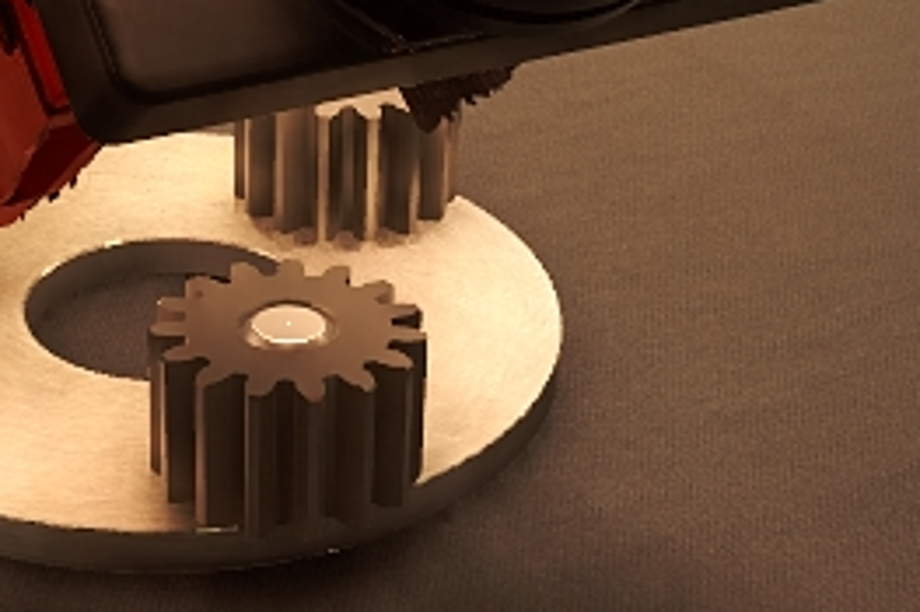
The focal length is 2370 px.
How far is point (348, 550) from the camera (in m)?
0.367
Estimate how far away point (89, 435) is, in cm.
37.8
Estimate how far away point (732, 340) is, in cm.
42.4
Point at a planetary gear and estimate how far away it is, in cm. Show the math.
Pixel: (355, 396)
Edge pixels: (150, 400), (426, 400)
Span in the image = 426 - 150 = 276 px
Actual span ≈ 4.2 cm
Depth = focal length * actual span / span in the image = 2370 * 4.2 / 276 = 36.1 cm
